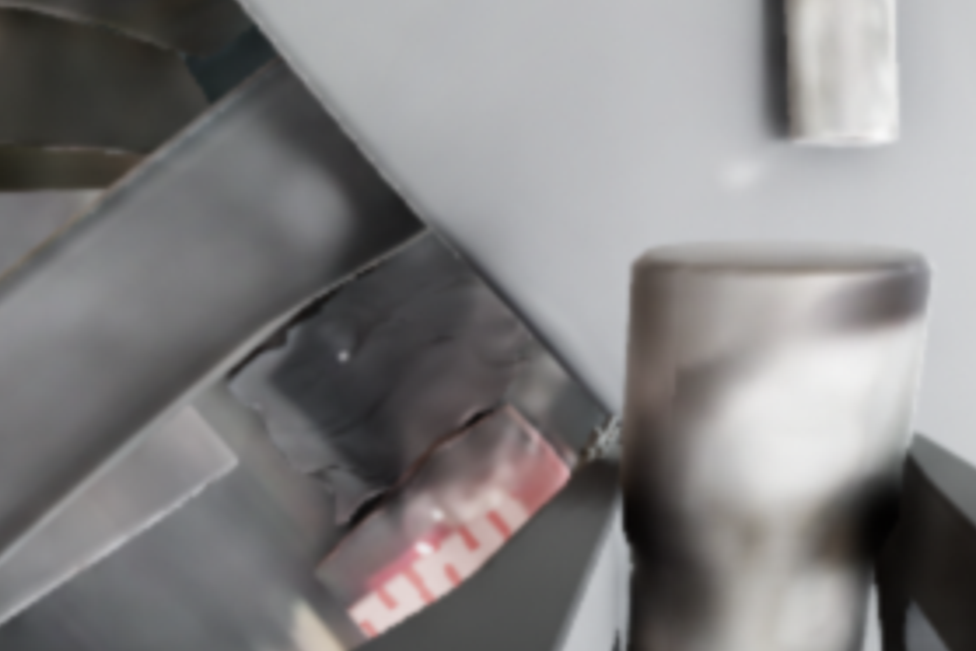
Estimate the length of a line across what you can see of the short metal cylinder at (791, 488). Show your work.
Physical span ~ 2.0 cm
Edges: (619, 478), (898, 495)
Apparent span = sqrt((898 - 619)**2 + (495 - 478)**2) = 280 px
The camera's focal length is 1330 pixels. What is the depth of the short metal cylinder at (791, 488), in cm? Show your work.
Depth = focal length * physical span / apparent span = 1330 * 2.0 / 280 = 9.5 cm
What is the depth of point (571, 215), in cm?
19.0
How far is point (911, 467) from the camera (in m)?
0.09
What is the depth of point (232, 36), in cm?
64.5
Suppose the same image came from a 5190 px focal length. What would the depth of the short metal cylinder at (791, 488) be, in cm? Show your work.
Depth = focal length * physical span / apparent span = 5190 * 2.0 / 280 = 37.1 cm
